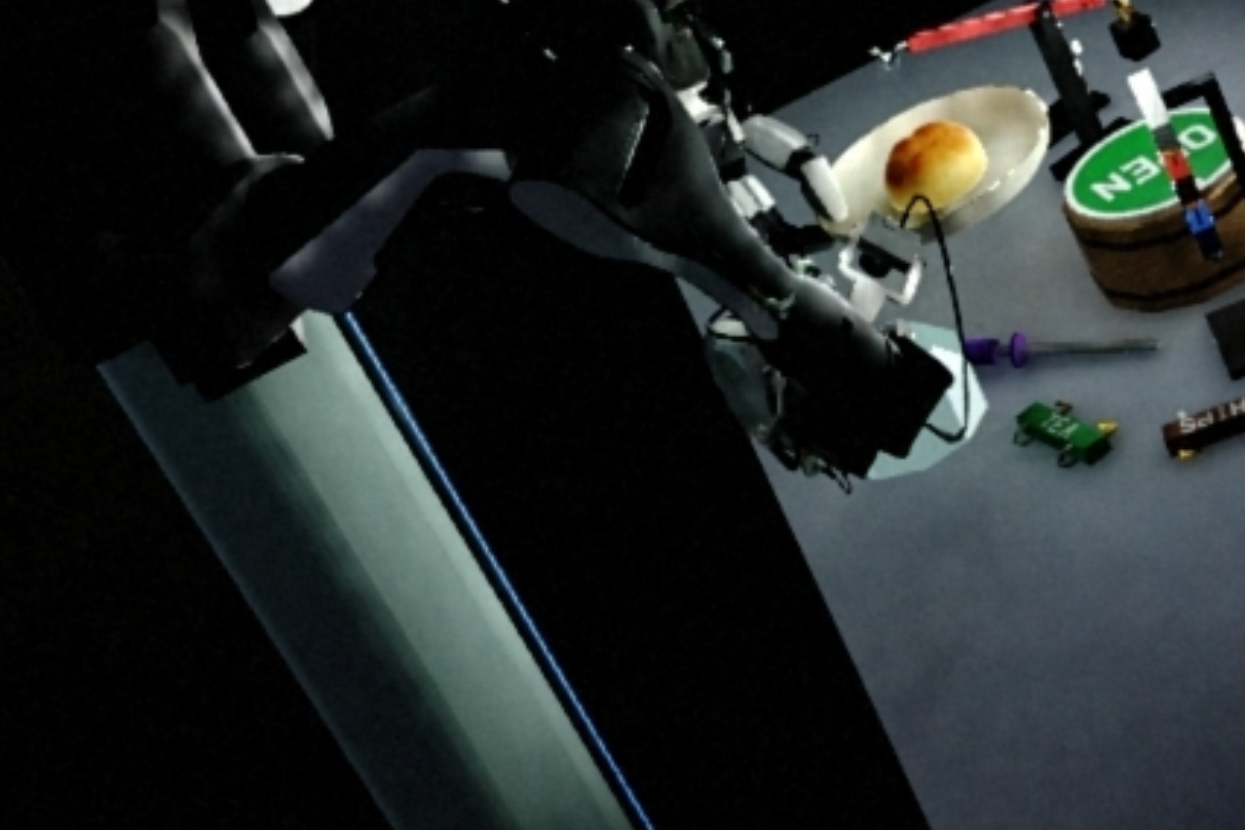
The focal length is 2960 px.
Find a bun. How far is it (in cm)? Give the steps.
Pixel: (927, 165)
Opposite edges: (888, 195), (975, 137)
Apparent size = sqrt((975 - 888)^2 + (195 - 137)^2) = 105 px
Real size: about 7.9 cm
Depth = focal length * real size / apparent size = 2960 * 7.9 / 105 = 222.7 cm
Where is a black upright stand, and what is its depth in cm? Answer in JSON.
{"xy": [1094, 135], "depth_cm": 232.7}
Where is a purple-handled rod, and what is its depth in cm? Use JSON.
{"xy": [983, 349], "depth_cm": 217.0}
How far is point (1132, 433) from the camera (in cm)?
203.8
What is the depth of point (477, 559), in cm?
209.8
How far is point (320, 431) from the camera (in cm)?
199.4
